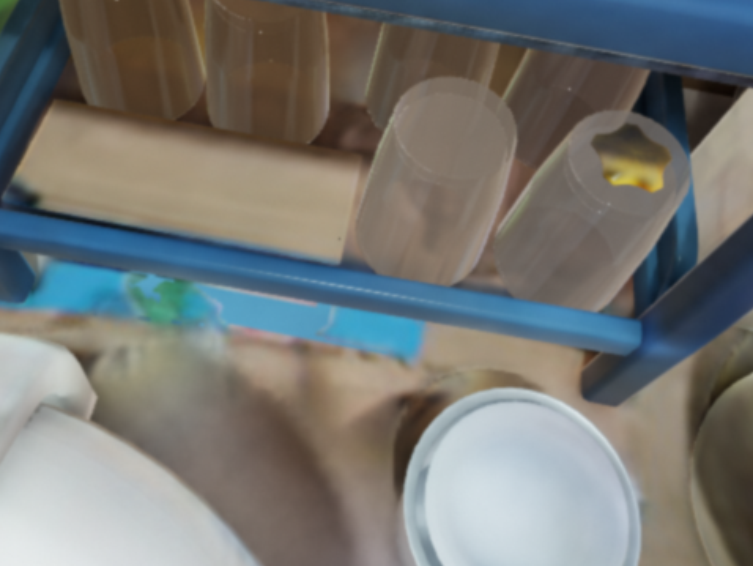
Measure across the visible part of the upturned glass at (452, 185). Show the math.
True size ≈ 6.2 cm
Endpoints: (373, 159), (500, 202)
Size in the image = √((500 - 373)² + (202 - 159)²) = 134 px
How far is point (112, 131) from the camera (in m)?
0.386
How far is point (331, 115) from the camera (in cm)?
43.4
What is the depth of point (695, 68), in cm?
21.6
